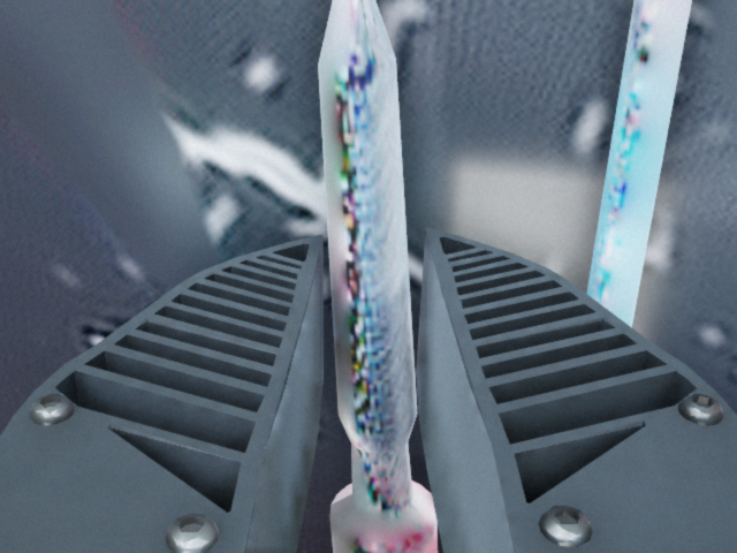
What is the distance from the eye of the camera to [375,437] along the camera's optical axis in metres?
0.12

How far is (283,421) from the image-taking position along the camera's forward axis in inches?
3.24

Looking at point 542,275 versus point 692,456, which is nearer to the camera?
point 692,456

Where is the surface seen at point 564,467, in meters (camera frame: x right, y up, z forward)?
(0.017, -0.017, 0.074)

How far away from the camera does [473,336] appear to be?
90 mm

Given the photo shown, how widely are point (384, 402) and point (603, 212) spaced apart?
0.123 ft

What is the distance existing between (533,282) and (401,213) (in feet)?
0.06

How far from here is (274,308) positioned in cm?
9.6

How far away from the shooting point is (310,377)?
0.10 metres

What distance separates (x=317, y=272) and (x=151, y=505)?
1.79 inches

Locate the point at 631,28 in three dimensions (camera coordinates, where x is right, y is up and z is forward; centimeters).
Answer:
(3.1, 2.9, 9.9)

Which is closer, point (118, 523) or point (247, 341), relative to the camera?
point (118, 523)

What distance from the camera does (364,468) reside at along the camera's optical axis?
0.12 meters

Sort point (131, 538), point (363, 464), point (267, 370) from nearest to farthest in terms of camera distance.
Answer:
1. point (131, 538)
2. point (267, 370)
3. point (363, 464)

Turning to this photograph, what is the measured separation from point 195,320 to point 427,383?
0.03 metres

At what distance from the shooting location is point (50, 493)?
2.66 inches

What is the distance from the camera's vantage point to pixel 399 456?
0.12m

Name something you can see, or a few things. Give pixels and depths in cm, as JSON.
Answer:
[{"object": "screwdriver", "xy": [363, 407], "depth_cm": 11.3}]
